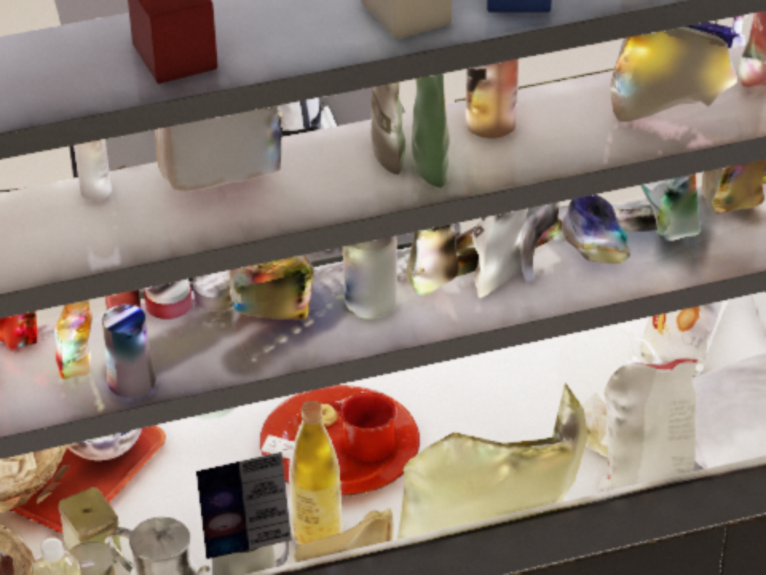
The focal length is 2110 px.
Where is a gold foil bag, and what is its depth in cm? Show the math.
Location: (466, 471)
Endpoints: (400, 514), (587, 431)
Span in pixels = sqrt((587 - 400)^2 + (514 - 431)^2) = 205 px
True span ≈ 30.6 cm
Distance = focal length * true span / span in pixels = 2110 * 30.6 / 205 = 315.0 cm
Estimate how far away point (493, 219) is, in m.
2.896
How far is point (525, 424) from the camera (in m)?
3.468
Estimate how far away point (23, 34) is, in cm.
266.8
